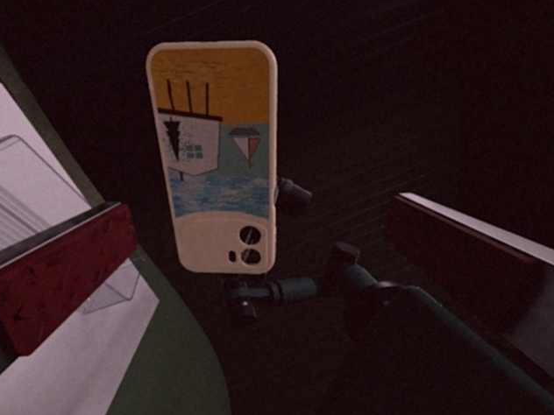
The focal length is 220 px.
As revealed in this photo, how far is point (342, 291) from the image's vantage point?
0.579m

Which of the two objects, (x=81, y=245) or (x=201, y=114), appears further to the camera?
(x=201, y=114)

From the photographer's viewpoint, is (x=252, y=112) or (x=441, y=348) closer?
(x=252, y=112)

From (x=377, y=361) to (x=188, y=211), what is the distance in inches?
15.67

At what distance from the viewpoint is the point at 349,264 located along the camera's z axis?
61.9cm

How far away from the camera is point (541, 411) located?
232mm

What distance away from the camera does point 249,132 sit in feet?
0.463

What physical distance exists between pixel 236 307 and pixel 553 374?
51.8 cm

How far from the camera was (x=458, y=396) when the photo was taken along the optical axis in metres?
0.276

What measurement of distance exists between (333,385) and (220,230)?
41.7 centimetres

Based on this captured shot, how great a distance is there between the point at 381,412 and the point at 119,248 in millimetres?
430

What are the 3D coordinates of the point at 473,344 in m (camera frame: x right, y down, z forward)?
(0.252, 0.177, 0.296)

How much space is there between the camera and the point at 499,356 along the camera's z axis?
277mm

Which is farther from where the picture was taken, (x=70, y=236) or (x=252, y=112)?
(x=252, y=112)

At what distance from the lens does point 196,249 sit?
17.2cm

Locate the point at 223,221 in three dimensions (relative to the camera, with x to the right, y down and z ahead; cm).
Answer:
(-4.3, 1.1, 16.3)

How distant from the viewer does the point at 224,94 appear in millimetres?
133

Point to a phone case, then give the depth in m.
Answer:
(209,191), 0.155 m
